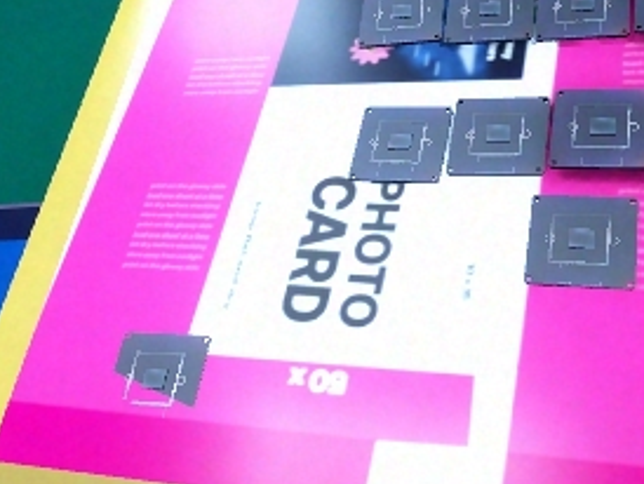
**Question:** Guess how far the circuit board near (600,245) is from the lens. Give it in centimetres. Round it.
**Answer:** 37

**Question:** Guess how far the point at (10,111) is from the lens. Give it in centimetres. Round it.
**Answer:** 60

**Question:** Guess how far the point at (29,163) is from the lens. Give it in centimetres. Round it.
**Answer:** 57

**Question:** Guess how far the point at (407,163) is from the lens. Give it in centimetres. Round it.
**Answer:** 41

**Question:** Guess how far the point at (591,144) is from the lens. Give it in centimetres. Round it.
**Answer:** 39

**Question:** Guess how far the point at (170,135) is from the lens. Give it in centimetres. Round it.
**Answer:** 46

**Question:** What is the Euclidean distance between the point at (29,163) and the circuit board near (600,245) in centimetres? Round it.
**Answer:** 33

